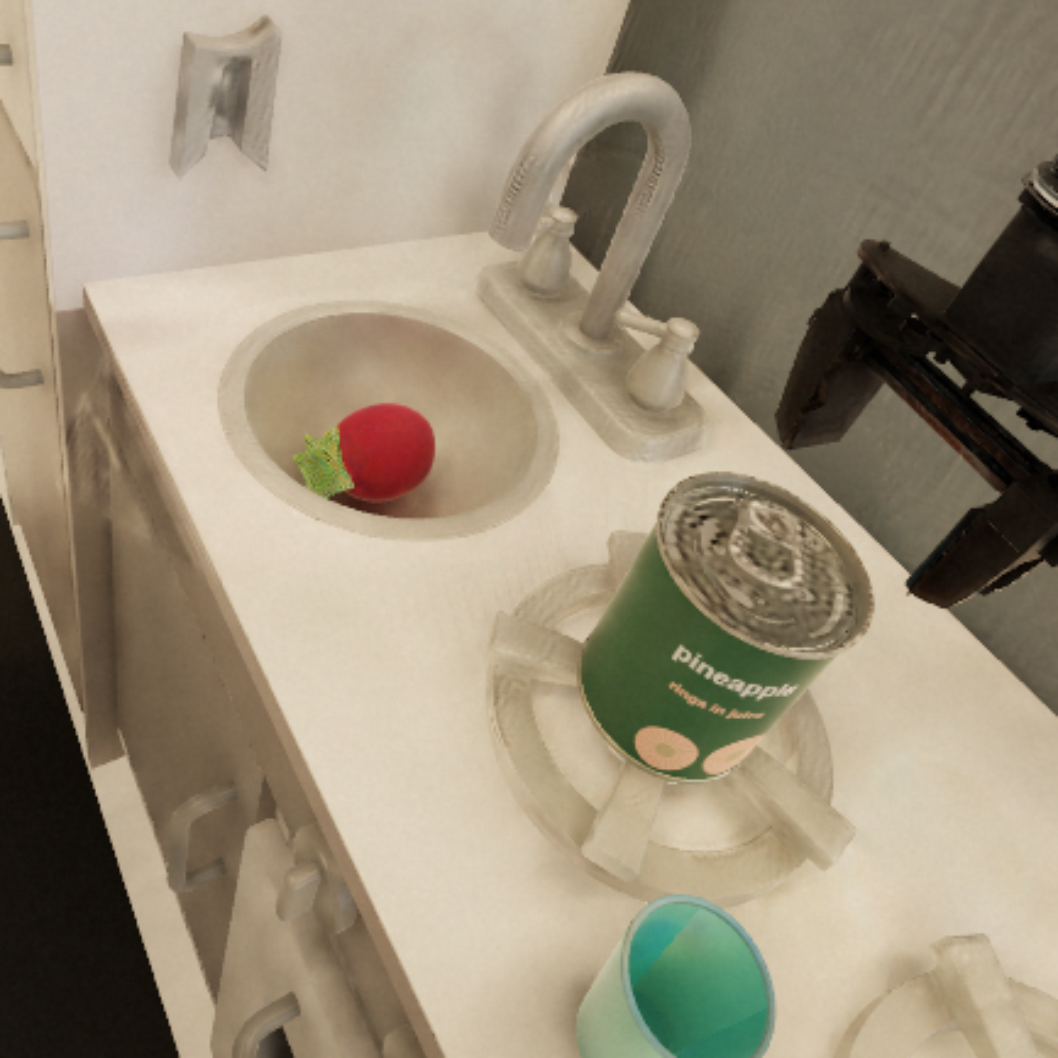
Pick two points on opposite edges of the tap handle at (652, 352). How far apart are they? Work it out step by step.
Actual span ≈ 4.6 cm
Opposite edges: (643, 410), (658, 320)
Apparent span = √((658 − 643)² + (410 − 320)²) = 91 px
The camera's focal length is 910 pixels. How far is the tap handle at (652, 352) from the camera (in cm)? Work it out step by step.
Depth = focal length × actual span / apparent span = 910 × 4.6 / 91 = 46.0 cm
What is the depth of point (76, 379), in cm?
48.4
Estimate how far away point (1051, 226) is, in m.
0.216
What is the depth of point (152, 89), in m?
0.400
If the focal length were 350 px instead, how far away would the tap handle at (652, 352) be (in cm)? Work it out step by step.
Depth = focal length × actual span / apparent span = 350 × 4.6 / 91 = 17.7 cm
